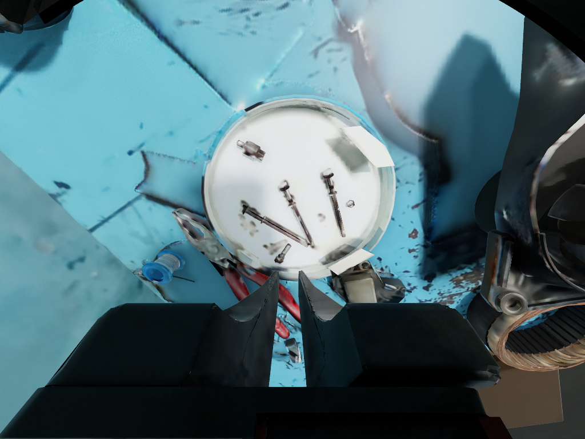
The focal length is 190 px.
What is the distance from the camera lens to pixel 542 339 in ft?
0.69

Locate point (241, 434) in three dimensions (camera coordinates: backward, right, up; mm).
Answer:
(-21, -6, -24)

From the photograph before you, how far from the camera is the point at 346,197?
177 millimetres

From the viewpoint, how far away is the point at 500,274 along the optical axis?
0.14 meters

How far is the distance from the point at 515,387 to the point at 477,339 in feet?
2.61

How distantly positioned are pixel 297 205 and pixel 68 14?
217mm

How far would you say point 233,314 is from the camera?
6.8 centimetres

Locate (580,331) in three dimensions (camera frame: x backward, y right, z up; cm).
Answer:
(-19.2, 28.8, -11.3)

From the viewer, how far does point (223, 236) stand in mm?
193

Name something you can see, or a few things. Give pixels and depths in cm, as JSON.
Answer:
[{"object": "blue solder spool", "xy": [163, 273], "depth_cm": 19.8}, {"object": "stepped metal cylinder", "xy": [247, 147], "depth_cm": 15.3}, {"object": "long bolt", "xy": [271, 224], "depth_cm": 18.7}]

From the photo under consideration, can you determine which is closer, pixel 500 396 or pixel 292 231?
pixel 292 231

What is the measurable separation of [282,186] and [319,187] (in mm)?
34

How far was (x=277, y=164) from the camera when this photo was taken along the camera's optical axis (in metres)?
0.17

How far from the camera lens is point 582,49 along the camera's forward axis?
0.030 feet

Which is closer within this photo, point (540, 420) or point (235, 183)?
point (235, 183)

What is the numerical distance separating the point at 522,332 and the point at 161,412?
0.36 m

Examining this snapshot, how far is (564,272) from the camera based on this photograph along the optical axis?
0.404 ft

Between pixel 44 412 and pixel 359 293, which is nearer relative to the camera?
pixel 44 412
